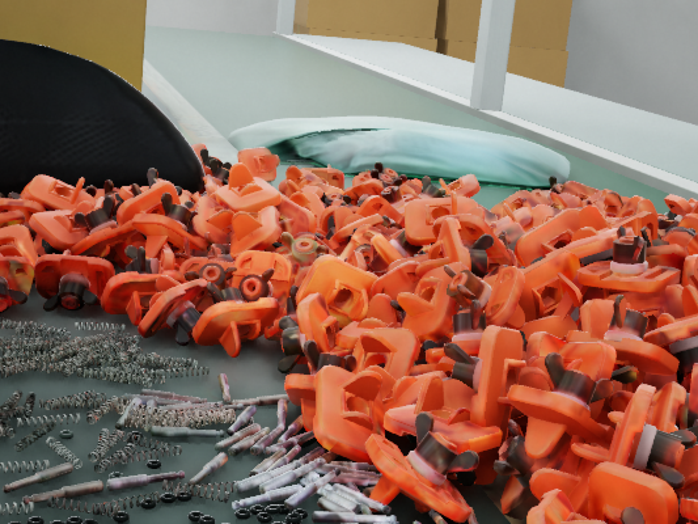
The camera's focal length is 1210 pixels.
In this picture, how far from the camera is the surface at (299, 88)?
about 1779 millimetres
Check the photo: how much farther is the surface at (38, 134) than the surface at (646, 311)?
about 274 millimetres
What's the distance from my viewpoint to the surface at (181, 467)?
about 400 millimetres
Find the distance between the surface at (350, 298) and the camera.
about 519 millimetres
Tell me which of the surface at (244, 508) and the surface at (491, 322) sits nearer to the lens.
the surface at (244, 508)
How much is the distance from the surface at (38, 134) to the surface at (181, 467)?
about 386 millimetres
